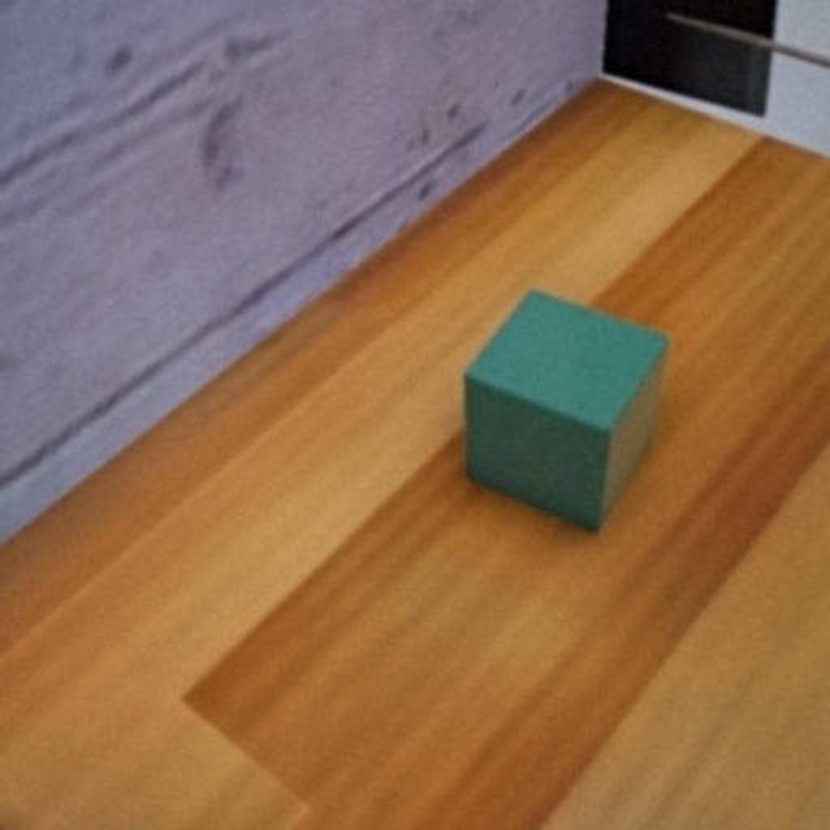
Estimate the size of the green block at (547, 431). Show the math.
Physical size ~ 3.9 cm
Edges: (518, 500), (599, 311)
Apparent size = sqrt((599 - 518)**2 + (500 - 311)**2) = 206 px
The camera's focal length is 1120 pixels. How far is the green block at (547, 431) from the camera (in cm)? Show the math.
Distance = focal length * physical size / apparent size = 1120 * 3.9 / 206 = 21.2 cm
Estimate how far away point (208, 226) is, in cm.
21.9
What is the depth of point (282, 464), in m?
0.224
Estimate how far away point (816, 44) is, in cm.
167.6
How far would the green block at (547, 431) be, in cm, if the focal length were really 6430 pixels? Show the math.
Distance = focal length * physical size / apparent size = 6430 * 3.9 / 206 = 121.7 cm
